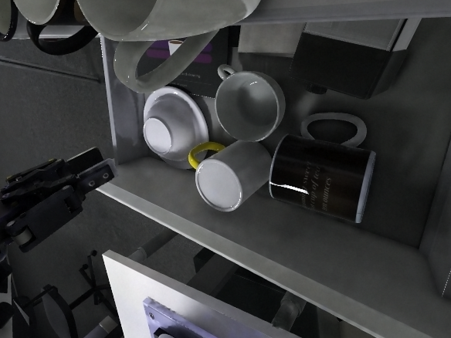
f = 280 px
**Question:** How broad is the white teacup at 240,103?
a: 5.1 centimeters
b: 19.2 centimeters
c: 37.1 centimeters
d: 9.9 centimeters
**Answer:** d

**Question:** Distance between the white teacup at 240,103 and the white mug at 220,170 please
a: 6.3 centimeters
b: 11.5 centimeters
**Answer:** b

